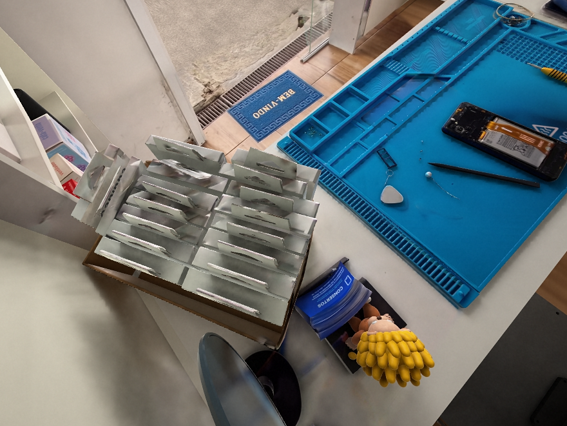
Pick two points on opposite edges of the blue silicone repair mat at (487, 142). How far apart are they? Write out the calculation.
Actual span ≈ 36.4 cm
Opposite edges: (387, 54), (557, 203)
Span in the image = √((557 - 387)² + (203 - 54)²) = 226 px
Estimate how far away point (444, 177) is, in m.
0.414
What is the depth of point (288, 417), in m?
0.298
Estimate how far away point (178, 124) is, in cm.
159.7
